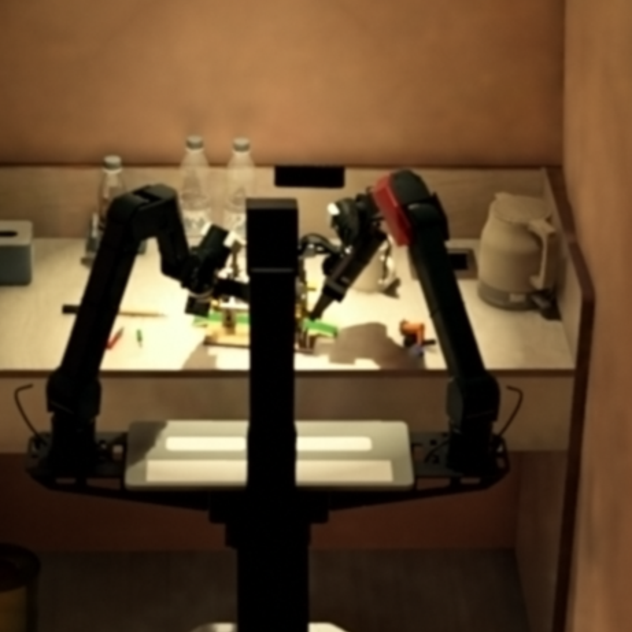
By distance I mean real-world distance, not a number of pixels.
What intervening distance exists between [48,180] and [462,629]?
48.62 inches

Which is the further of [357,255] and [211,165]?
[211,165]

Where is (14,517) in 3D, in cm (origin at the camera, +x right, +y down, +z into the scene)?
(-63.4, 42.4, 480.2)

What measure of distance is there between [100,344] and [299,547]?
1.586 feet

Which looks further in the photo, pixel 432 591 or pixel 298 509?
pixel 432 591

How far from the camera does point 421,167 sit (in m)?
4.457

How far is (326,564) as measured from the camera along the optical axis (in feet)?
15.836

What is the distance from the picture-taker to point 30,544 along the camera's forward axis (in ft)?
15.867

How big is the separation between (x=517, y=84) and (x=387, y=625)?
1134mm

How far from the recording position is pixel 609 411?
12.698ft

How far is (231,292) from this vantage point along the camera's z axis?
3937mm

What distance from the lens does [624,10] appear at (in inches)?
147.01

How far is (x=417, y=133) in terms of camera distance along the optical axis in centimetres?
443.1

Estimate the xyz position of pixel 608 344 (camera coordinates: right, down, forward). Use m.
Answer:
(0.500, 0.049, 3.883)

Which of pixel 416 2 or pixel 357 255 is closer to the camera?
pixel 357 255

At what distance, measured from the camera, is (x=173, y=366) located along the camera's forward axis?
4035mm

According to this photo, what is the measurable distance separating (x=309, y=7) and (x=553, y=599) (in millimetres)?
1215
